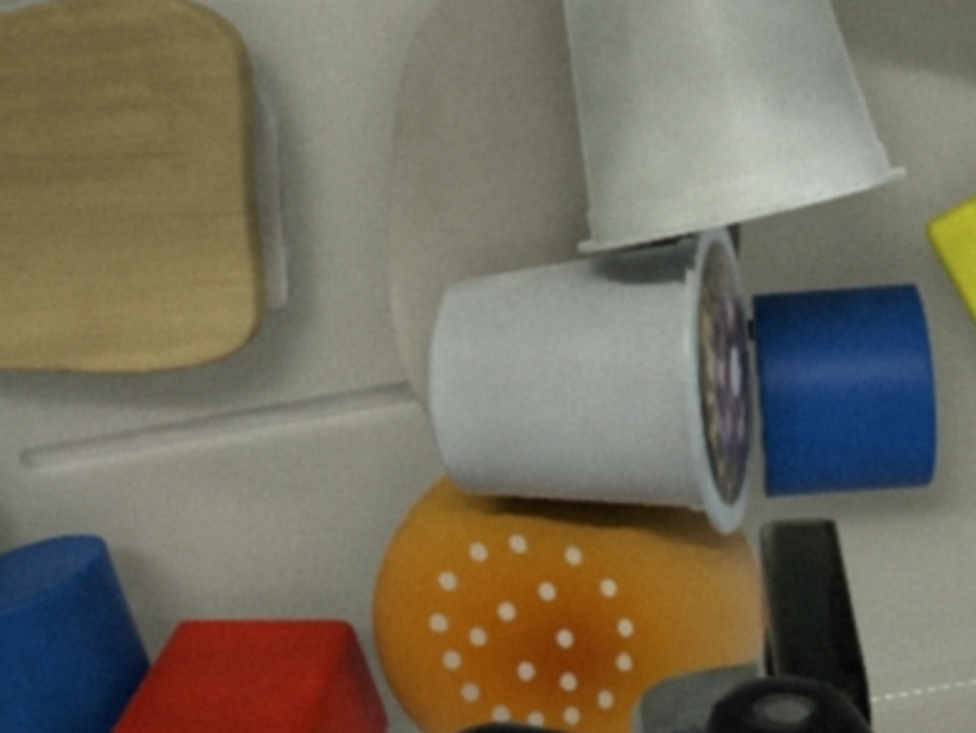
The real-world width of the short blue toy cylinder located at [839, 401] is close to 3 centimetres.
